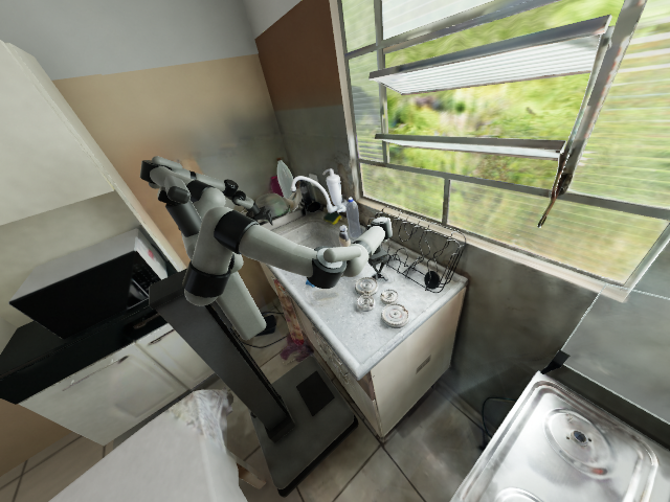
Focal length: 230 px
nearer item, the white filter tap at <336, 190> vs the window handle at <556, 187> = the window handle
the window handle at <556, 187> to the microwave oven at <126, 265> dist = 164.6 centimeters
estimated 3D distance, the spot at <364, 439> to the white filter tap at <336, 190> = 136.7 centimeters
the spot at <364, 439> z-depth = 128.8 centimeters
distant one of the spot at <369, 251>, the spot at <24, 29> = the spot at <24, 29>
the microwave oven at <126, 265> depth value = 112.5 centimeters
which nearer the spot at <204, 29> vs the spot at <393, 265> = the spot at <393, 265>
